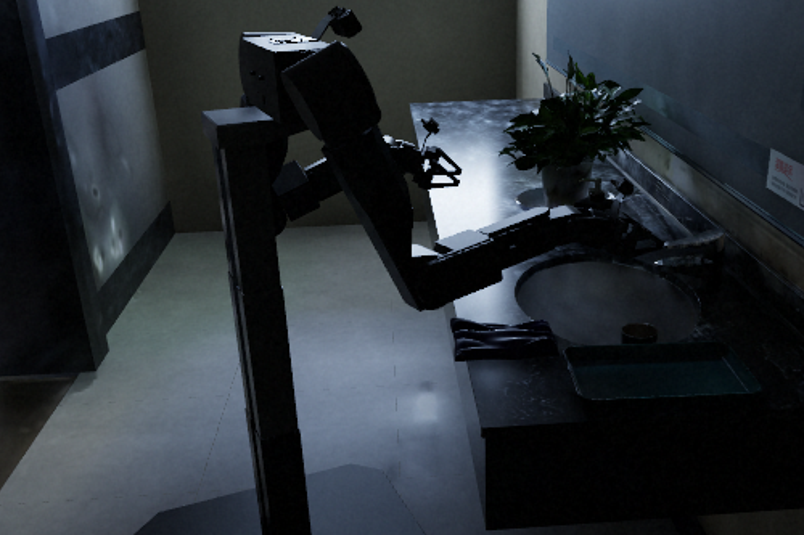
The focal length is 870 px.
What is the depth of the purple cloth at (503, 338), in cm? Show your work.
Actual span: about 18.3 cm
Edge pixels: (453, 338), (555, 338)
Span in the image = 555 - 453 = 102 px
Depth = focal length * actual span / span in the image = 870 * 18.3 / 102 = 156.1 cm
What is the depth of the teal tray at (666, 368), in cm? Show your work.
Actual span: about 28.0 cm
Edge pixels: (572, 378), (750, 371)
Span in the image = sqrt((750 - 572)^2 + (378 - 371)^2) = 178 px
Depth = focal length * actual span / span in the image = 870 * 28.0 / 178 = 136.9 cm
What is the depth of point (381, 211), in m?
1.432
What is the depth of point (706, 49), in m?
1.785
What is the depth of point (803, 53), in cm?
137.9
